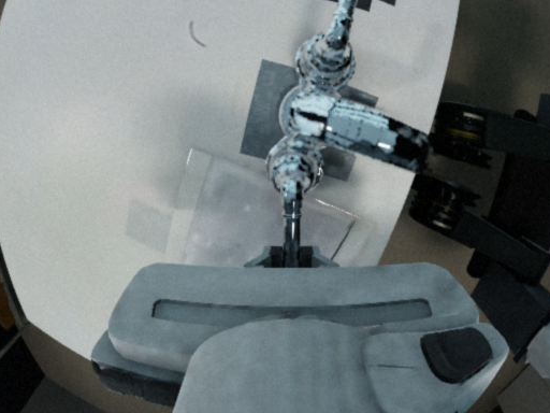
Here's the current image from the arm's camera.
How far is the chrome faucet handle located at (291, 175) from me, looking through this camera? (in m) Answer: 0.183
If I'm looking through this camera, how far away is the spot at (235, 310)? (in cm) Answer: 12.2
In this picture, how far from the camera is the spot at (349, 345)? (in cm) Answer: 6.8
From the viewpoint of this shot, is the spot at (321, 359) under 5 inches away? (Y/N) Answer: Y
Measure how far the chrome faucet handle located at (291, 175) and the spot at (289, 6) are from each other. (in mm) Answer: 172
